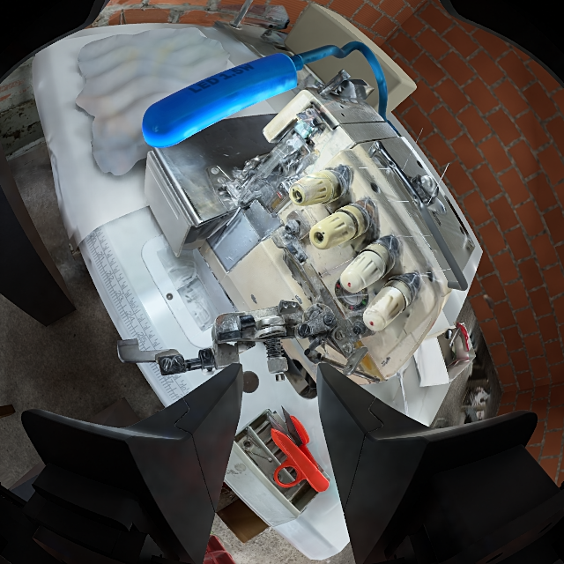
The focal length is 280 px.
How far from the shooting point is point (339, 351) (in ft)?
0.663

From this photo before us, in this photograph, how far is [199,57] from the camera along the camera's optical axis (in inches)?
17.03

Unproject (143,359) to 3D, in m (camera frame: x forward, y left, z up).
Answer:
(0.167, 0.093, -0.052)

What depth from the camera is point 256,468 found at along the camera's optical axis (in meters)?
0.254

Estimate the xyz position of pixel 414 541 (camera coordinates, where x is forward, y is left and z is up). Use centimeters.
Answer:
(3.0, -2.3, -4.5)

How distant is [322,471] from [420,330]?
0.226 metres

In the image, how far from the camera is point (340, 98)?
195 millimetres

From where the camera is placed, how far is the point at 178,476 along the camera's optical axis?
46 millimetres

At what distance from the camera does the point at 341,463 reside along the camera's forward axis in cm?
6.9

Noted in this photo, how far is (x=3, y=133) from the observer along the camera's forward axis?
24.44 inches

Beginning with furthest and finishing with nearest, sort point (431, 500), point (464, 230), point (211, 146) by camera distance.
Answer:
point (211, 146), point (464, 230), point (431, 500)

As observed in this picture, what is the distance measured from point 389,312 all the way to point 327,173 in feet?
0.307

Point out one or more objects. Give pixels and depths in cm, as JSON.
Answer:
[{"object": "red thread snips", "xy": [294, 458], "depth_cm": 26.4}, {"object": "metal sewing machine mechanism", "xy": [218, 357], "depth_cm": 17.6}, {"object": "cream tension knob", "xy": [299, 195], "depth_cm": 16.1}, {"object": "blue machine lamp", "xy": [176, 126], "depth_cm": 10.0}]

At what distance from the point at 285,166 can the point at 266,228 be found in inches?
2.25

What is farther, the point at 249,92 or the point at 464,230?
the point at 464,230

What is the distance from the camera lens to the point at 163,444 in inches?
1.66

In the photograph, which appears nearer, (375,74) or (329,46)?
(329,46)

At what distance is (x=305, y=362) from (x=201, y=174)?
8.70 inches
